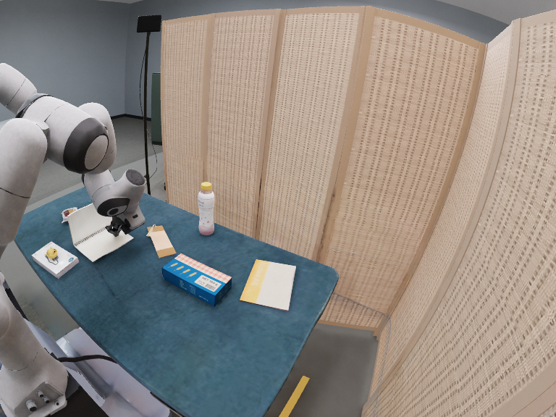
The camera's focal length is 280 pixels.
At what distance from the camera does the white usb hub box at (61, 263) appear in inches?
Approximately 30.3 inches.
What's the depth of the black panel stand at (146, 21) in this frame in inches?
It's 51.6 inches away.
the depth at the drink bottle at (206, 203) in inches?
Roughly 40.2 inches from the viewpoint.
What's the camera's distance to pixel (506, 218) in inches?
Its depth is about 20.4 inches.
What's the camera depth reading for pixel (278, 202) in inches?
That's 60.7 inches.
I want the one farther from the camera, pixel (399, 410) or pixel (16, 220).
Pixel (399, 410) is the farther one.
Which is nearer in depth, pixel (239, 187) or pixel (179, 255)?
Pixel (179, 255) sits closer.
